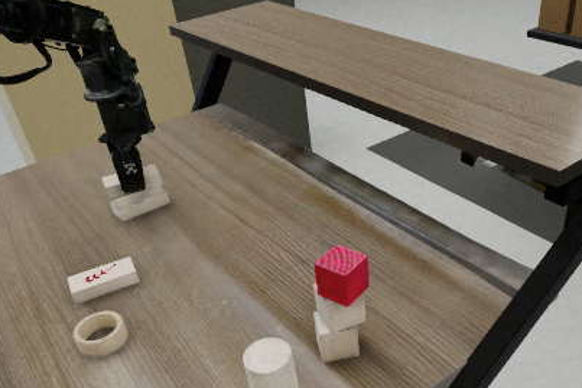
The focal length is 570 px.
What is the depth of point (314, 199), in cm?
66.2
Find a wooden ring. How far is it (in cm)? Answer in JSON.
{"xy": [78, 331], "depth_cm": 49.0}
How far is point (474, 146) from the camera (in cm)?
46.4
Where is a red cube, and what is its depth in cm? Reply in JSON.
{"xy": [347, 264], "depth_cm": 41.2}
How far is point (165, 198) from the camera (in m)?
0.67
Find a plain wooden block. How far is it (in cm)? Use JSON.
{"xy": [344, 346], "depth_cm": 45.3}
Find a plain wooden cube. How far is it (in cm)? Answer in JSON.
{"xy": [334, 320], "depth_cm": 43.4}
